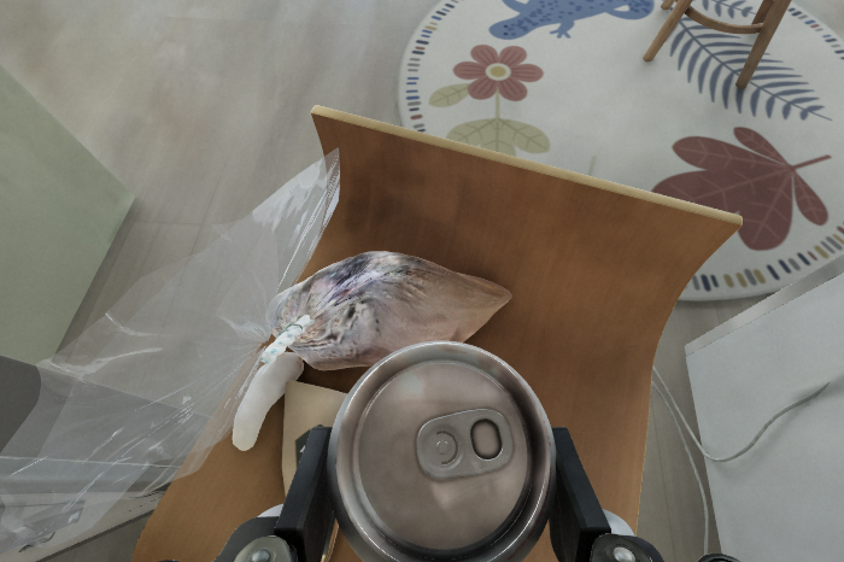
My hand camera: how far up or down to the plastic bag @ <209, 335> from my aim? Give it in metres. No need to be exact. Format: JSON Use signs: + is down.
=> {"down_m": -0.01}
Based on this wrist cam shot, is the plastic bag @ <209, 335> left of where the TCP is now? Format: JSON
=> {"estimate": true}
